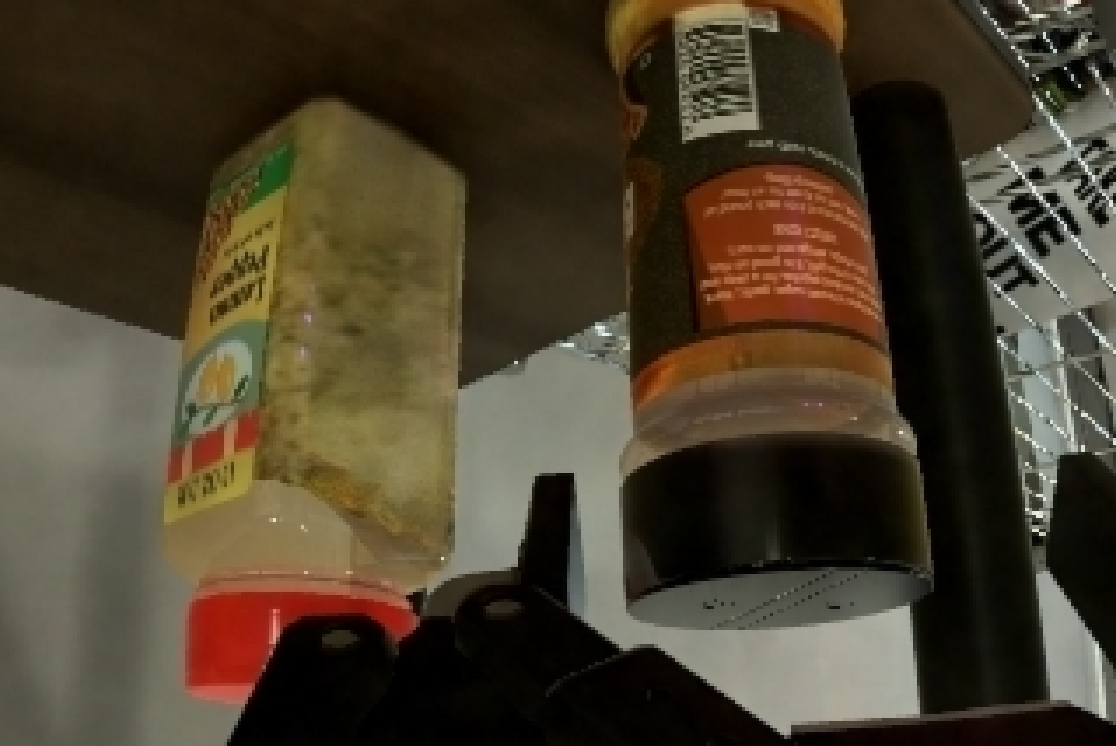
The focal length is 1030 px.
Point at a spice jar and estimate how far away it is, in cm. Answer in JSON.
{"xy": [785, 239], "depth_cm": 17.7}
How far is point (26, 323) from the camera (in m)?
0.41
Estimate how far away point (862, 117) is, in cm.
25.4
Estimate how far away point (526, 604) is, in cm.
11.5
